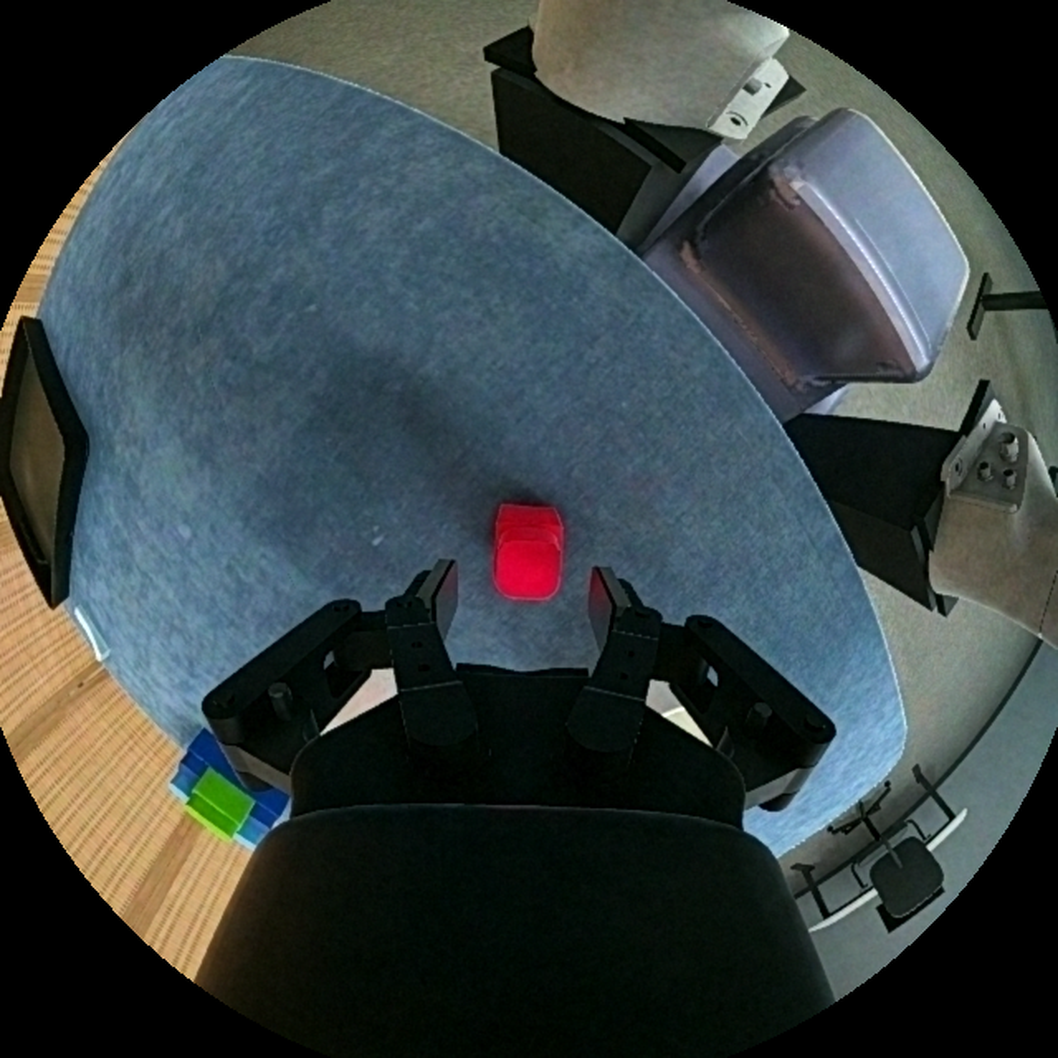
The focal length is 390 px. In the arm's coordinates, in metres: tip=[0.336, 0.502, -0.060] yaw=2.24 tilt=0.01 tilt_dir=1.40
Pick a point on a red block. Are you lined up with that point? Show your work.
Red block: pixel (539, 549)
Going straight down, the gripper lands at: (524, 569)
Gap right in the image ≈ 0.006 m
Gap up in the image ≈ 0.009 m
Image right, in the arm's axes = (cos(yaw), sin(yaw)) = (cos(2.24), sin(2.24)) = (-0.620, 0.784)
Image up, in the arm's axes = (-sin(yaw), cos(yaw)) = (-0.784, -0.620)
Move = gap right × image right + gap up × image up = 0.006 × (-0.620, 0.784) + 0.009 × (-0.784, -0.620) = (-0.011, -0.001) m
Goal = tip + move = (0.336, 0.502) + (-0.011, -0.001) = (0.325, 0.501) m
Length of the move = √((-0.011)² + (-0.001)²) = 0.011 m
Lined up (within 0.02 m)? 0.011 < 0.02, so yes
